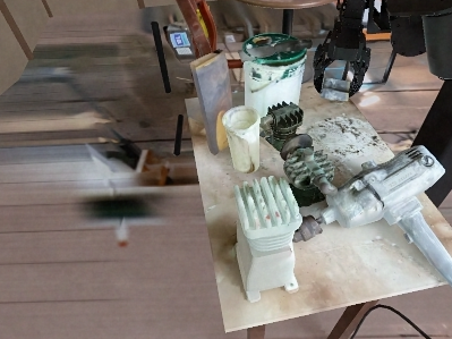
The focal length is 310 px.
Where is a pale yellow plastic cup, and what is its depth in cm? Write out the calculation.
Location: (247, 118)
Opposite edges: (238, 106), (254, 172)
Apparent size = sqrt((254 - 238)^2 + (172 - 106)^2) = 68 px
Physical size ≈ 18.5 cm
Distance from the camera = focal length * physical size / apparent size = 310 * 18.5 / 68 = 84.3 cm
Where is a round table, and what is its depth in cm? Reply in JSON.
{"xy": [279, 2], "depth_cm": 241.0}
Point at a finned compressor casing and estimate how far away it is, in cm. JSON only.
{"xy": [264, 260], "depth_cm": 54.8}
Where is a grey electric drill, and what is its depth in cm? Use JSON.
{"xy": [369, 193], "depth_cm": 65.7}
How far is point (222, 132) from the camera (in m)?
0.904
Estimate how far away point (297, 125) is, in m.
0.858
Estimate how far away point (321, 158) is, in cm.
72.7
